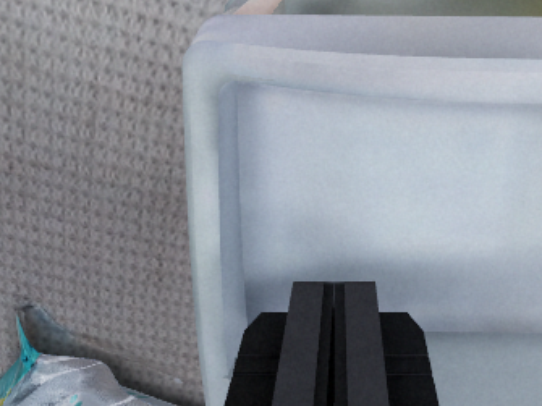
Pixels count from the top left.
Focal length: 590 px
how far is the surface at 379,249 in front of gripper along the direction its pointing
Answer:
0.073 metres
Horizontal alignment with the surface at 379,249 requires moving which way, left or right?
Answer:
Right
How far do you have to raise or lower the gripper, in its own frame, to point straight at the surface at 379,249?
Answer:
0.022 metres down
